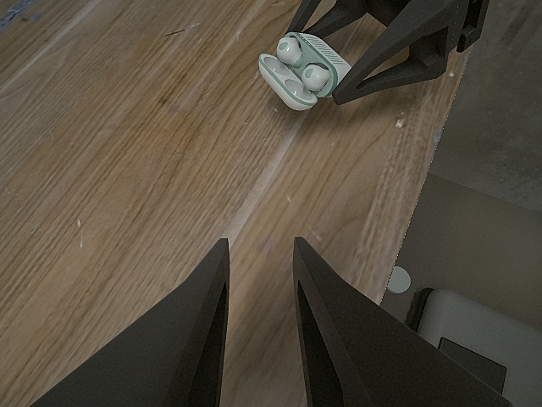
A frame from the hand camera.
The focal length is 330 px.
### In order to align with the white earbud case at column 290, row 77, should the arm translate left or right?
Right.

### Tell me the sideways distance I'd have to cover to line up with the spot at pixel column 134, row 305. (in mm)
86mm left.

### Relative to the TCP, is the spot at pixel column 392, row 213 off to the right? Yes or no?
Yes.

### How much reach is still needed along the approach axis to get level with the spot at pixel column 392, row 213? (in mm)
Approximately 110mm.

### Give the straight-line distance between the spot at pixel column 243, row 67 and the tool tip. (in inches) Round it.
Approximately 10in.

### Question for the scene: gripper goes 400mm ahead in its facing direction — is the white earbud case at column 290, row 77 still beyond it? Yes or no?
No.

